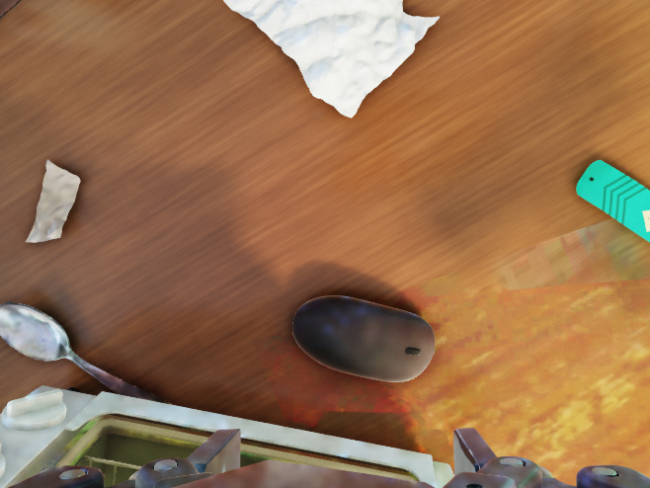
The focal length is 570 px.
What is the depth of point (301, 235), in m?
0.467
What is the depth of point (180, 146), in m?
0.455
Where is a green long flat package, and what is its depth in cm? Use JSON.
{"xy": [642, 209], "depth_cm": 44.7}
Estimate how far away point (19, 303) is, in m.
0.467
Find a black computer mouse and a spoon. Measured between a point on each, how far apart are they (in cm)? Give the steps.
Black computer mouse: pixel (338, 330), depth ≈ 45.1 cm
Spoon: pixel (35, 325), depth ≈ 48.6 cm
Offset across the image ≈ 26.1 cm
Depth offset = 48.6 − 45.1 = 3.5 cm
Straight-line distance = √(offset across the image² + depth offset²) = √(26.1² + 3.5²) = 26.3 cm
